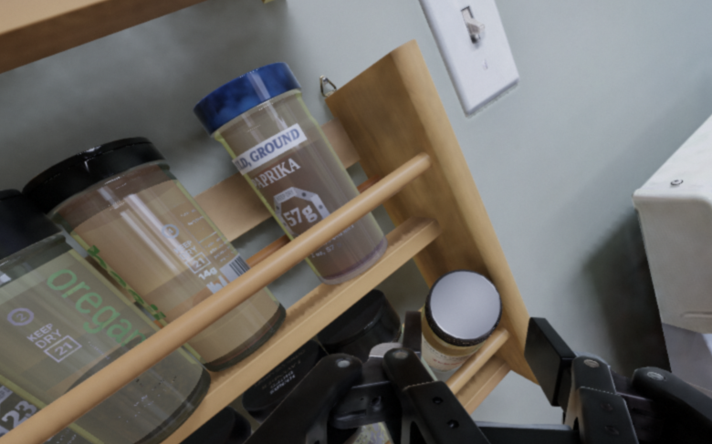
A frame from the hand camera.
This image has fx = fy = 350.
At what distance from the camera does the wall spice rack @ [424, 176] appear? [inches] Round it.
8
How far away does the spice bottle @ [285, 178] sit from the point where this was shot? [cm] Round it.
18
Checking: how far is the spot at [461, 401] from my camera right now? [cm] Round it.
23
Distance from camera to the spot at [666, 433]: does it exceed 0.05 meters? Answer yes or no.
yes
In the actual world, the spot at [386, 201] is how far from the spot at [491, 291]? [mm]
106
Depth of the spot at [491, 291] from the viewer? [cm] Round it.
18
